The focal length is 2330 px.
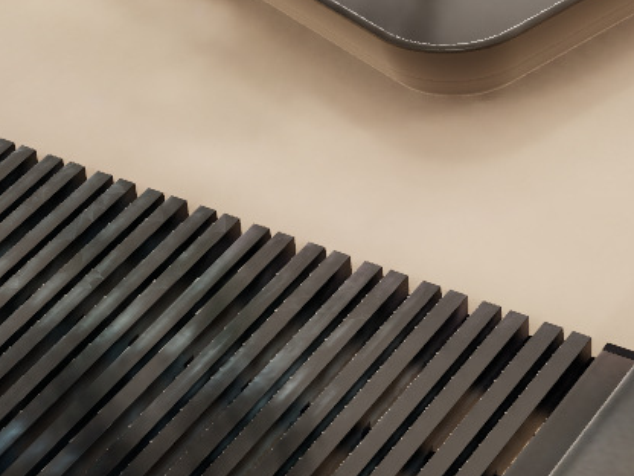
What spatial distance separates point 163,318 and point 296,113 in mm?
123

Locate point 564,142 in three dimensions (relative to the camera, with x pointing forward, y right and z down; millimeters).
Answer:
(620, 65, -25)

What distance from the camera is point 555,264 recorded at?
1.903 ft

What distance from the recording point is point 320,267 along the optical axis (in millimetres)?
543

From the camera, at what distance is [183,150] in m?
0.631

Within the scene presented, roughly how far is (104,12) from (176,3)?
2.1 centimetres

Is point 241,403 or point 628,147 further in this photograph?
point 628,147

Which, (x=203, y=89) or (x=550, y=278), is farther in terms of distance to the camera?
(x=203, y=89)

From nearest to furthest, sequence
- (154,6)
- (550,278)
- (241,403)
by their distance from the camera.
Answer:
(241,403)
(550,278)
(154,6)

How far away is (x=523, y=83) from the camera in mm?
643

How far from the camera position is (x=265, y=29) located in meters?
0.674

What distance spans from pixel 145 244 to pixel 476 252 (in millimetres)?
86

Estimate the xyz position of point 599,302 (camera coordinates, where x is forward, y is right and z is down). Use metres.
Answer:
(0.567, 0.068, 0.016)

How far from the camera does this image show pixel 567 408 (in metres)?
0.499

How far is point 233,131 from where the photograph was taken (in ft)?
2.086

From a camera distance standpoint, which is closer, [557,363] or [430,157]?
[557,363]

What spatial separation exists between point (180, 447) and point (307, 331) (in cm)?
4.3

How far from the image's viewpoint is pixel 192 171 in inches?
24.52

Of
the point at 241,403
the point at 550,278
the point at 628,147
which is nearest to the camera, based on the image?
the point at 241,403

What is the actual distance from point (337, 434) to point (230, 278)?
0.063 m

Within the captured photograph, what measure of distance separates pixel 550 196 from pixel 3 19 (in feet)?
0.606

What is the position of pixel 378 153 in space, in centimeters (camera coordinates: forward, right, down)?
(62.3, 1.6, -2.3)

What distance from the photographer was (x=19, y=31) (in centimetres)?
68.5
